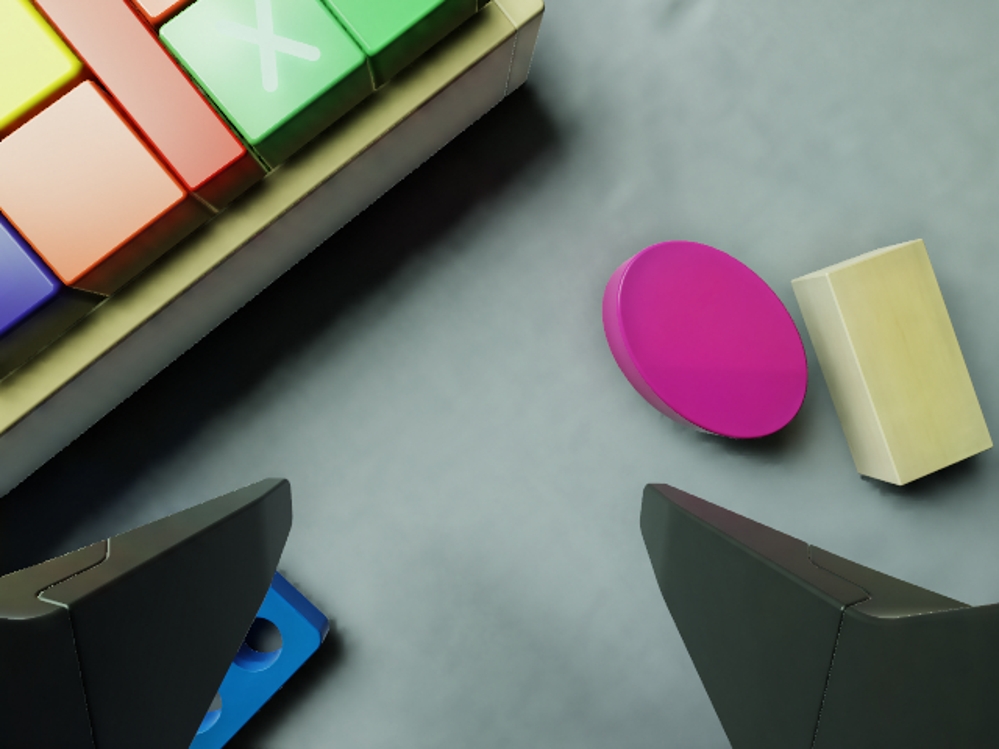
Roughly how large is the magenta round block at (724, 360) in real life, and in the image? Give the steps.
Real size ~ 5.9 cm
Endpoints: (626, 261), (788, 424)
Apparent size = sqrt((788 - 626)**2 + (424 - 261)**2) = 230 px
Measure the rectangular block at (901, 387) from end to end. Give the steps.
Real size ~ 6.0 cm
Endpoints: (855, 257), (931, 472)
Apparent size = sqrt((931 - 855)**2 + (472 - 257)**2) = 228 px
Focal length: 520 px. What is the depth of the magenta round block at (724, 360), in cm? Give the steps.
Depth = focal length * real size / apparent size = 520 * 5.9 / 230 = 13.3 cm
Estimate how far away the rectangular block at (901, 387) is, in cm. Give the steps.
Depth = focal length * real size / apparent size = 520 * 6.0 / 228 = 13.7 cm
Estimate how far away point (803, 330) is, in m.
0.151
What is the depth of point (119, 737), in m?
0.060
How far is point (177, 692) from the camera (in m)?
0.070
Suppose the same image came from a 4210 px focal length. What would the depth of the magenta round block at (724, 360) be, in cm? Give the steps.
Depth = focal length * real size / apparent size = 4210 * 5.9 / 230 = 108.0 cm
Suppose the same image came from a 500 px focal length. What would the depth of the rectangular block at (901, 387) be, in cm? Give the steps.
Depth = focal length * real size / apparent size = 500 * 6.0 / 228 = 13.2 cm
